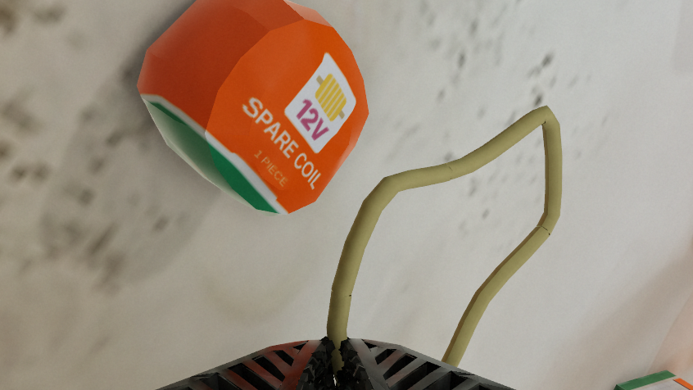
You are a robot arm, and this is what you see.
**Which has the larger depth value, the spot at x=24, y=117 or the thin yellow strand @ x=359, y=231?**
spot at x=24, y=117

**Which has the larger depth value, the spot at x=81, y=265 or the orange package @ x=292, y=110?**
spot at x=81, y=265

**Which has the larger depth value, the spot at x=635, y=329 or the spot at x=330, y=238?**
spot at x=635, y=329

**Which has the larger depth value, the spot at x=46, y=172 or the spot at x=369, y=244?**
spot at x=369, y=244

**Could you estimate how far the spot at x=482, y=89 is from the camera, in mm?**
212

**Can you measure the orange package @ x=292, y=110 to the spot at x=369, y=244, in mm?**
79

